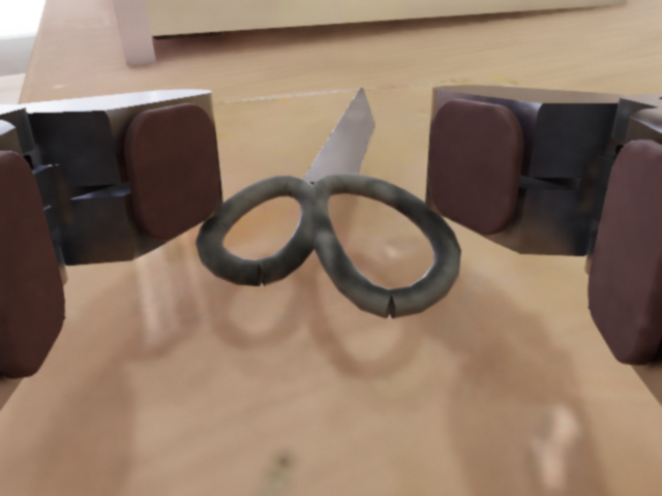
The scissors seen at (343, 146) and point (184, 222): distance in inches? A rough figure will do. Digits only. 3
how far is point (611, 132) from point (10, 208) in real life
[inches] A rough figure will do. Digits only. 4
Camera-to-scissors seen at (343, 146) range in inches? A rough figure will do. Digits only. 7
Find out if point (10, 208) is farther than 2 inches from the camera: yes
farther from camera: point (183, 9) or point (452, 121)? point (183, 9)
